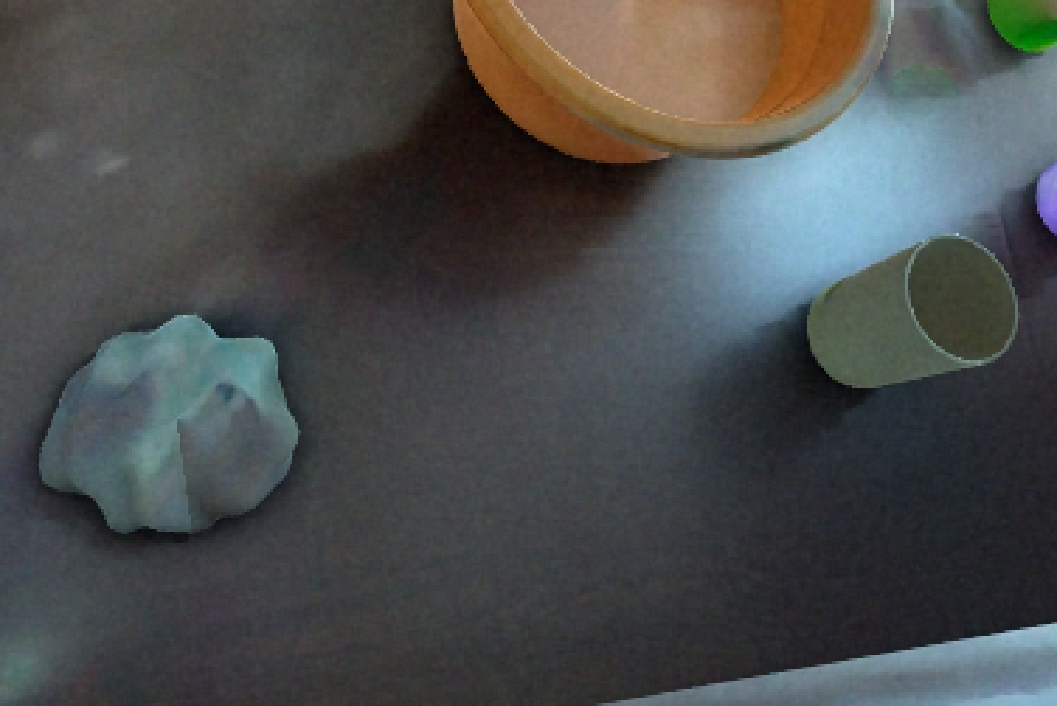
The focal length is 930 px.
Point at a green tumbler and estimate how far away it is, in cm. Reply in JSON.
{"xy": [962, 307], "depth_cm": 60.5}
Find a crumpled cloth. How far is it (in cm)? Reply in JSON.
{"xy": [203, 426], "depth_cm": 48.6}
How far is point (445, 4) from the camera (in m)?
0.631
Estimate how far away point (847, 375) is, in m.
0.623
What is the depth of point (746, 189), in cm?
66.0
